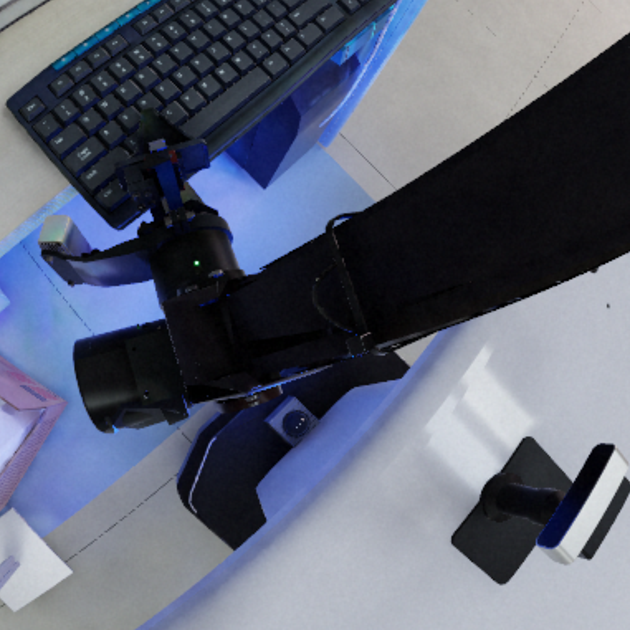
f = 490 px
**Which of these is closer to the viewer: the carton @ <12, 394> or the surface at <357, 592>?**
The surface at <357, 592>.

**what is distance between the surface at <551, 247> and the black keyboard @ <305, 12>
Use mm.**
379 mm.

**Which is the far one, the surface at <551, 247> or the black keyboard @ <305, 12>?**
The black keyboard @ <305, 12>.

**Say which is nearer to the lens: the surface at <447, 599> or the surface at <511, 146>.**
The surface at <511, 146>.

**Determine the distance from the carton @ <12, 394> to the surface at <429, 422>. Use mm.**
665 mm.

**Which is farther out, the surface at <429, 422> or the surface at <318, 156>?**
The surface at <318, 156>.

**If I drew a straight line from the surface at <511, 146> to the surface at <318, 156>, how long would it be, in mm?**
1157 mm.

